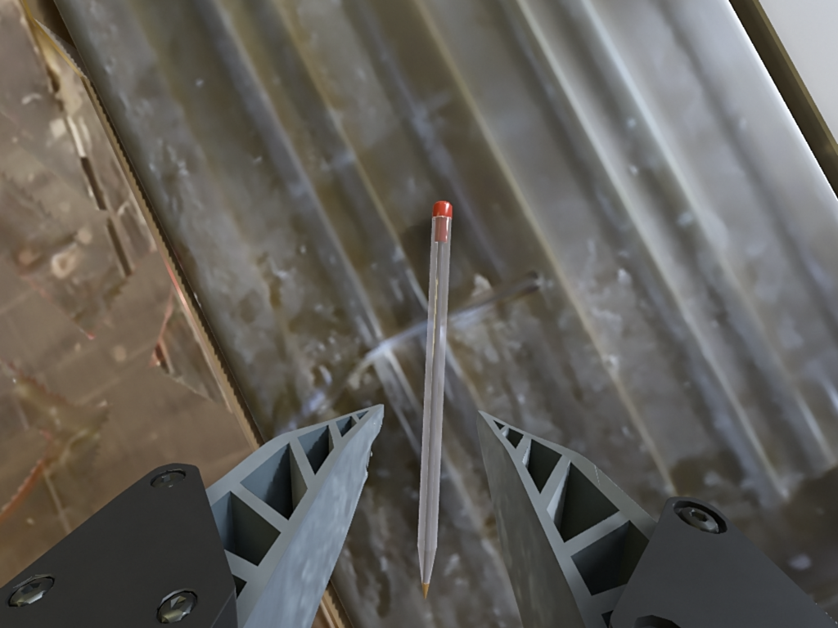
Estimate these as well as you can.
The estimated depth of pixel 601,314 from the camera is 5 inches.
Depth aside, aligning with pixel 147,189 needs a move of 4 inches to the left and 3 inches up.
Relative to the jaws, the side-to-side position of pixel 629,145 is 3 inches to the right.
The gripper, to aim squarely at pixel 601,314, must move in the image up.
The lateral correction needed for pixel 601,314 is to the right.
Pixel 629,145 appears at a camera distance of 5 inches.
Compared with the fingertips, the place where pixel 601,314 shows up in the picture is higher.
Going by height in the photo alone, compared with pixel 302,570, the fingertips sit higher.
